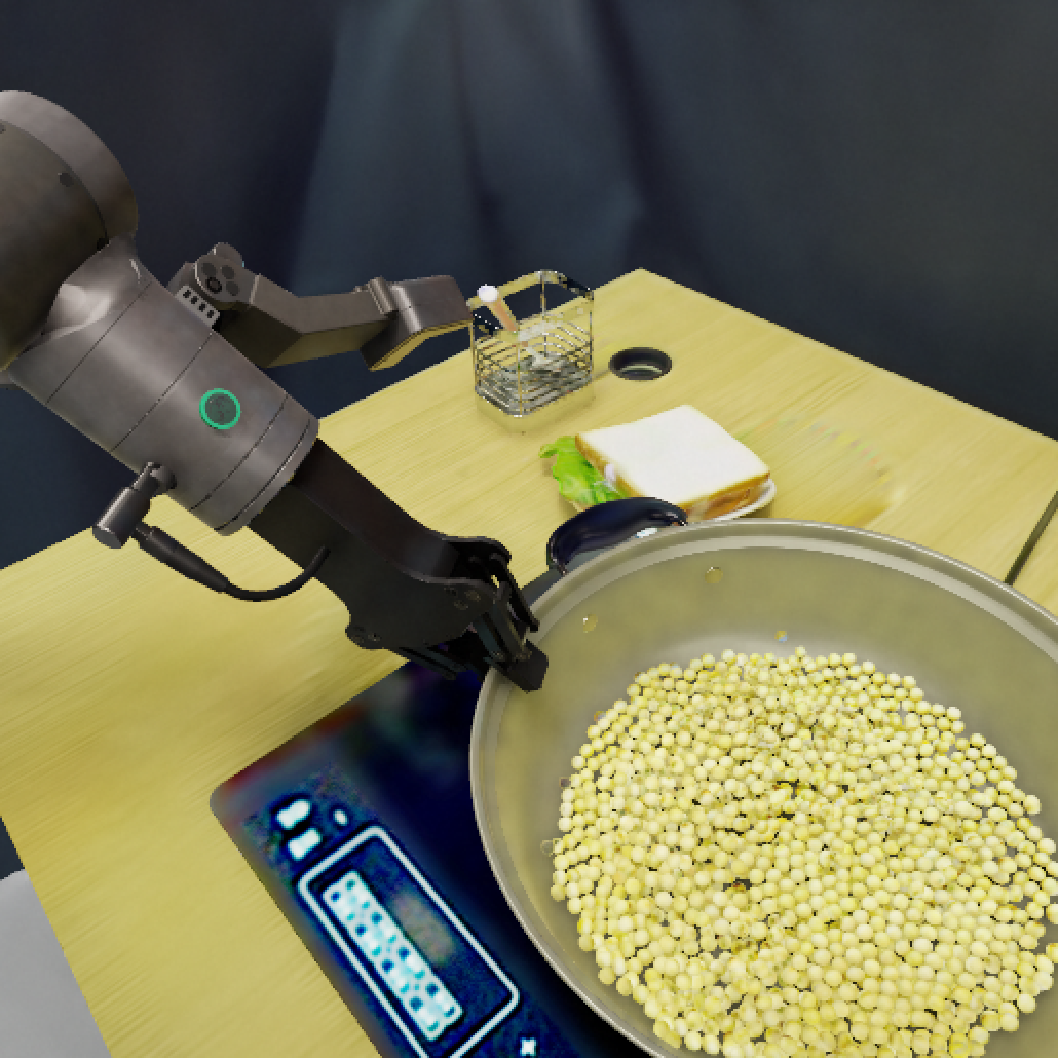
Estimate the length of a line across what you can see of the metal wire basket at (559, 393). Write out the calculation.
Physical size ≈ 10.9 cm
Opposite edges: (472, 354), (591, 351)
Size in pixels = sqrt((591 - 472)^2 + (354 - 351)^2) = 119 px
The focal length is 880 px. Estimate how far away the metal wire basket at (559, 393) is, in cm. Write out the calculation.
Depth = focal length * physical size / size in pixels = 880 * 10.9 / 119 = 80.6 cm
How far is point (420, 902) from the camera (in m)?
0.43
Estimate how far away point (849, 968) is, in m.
0.36
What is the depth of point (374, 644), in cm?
39.1
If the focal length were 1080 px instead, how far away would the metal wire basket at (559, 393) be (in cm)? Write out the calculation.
Depth = focal length * physical size / size in pixels = 1080 * 10.9 / 119 = 98.9 cm
